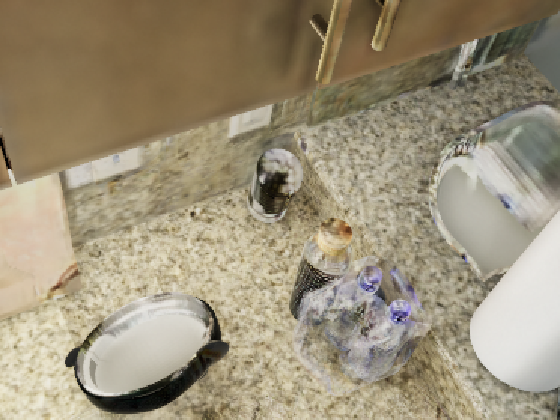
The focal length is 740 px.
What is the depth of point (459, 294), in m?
1.091
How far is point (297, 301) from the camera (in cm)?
113.7
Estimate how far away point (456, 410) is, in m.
1.089
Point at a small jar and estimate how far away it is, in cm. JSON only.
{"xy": [264, 188], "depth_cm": 116.9}
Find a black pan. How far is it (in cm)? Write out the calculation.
Pixel: (163, 331)
Edges: (85, 395), (213, 310)
Size in pixels = sqrt((213 - 85)**2 + (395 - 310)**2) = 154 px
Actual size ~ 21.4 cm
Depth = focal length * actual size / size in pixels = 740 * 21.4 / 154 = 102.8 cm
